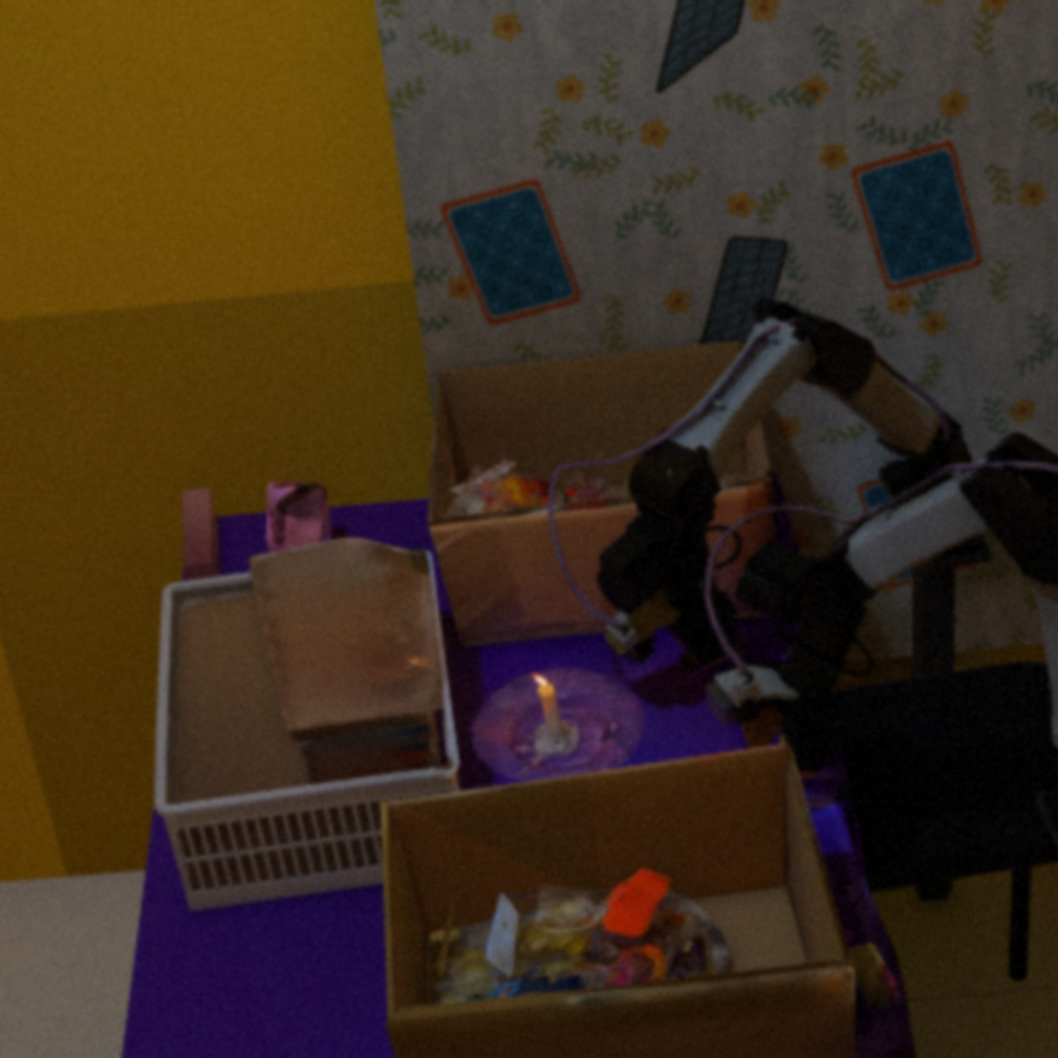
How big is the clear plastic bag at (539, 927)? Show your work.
Actual size ≈ 9.7 cm
Edges: (494, 923), (594, 933)
Size in pixels = √((594 − 494)² + (933 − 923)²) = 100 px
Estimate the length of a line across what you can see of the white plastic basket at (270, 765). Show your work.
Actual size ≈ 30.4 cm
Edges: (156, 739), (449, 700)
Size in pixels = √((449 − 156)² + (739 − 700)²) = 296 px
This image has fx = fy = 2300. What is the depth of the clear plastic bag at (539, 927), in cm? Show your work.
Distance = focal length × actual size ÷ size in pixels = 2300 × 9.7 ÷ 100 = 223.1 cm
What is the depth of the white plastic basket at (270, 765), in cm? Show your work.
Distance = focal length × actual size ÷ size in pixels = 2300 × 30.4 ÷ 296 = 236.2 cm
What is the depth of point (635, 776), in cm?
219.3
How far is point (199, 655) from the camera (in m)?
2.51
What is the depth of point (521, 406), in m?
2.85
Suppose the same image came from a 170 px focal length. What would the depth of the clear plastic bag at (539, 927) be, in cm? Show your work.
Distance = focal length × actual size ÷ size in pixels = 170 × 9.7 ÷ 100 = 16.5 cm
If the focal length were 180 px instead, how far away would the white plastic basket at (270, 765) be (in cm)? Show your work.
Distance = focal length × actual size ÷ size in pixels = 180 × 30.4 ÷ 296 = 18.5 cm
